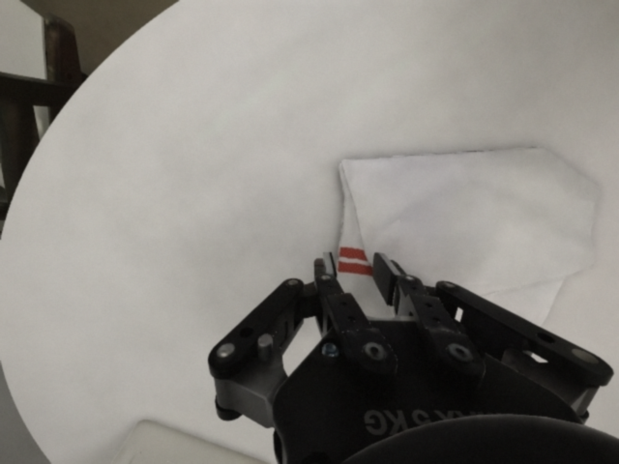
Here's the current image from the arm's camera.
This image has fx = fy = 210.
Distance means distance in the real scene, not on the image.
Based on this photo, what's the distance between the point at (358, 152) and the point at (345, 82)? approximately 5.1 centimeters
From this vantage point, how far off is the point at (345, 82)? approximately 15.9 centimeters
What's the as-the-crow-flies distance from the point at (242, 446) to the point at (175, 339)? approximately 18.1 centimeters
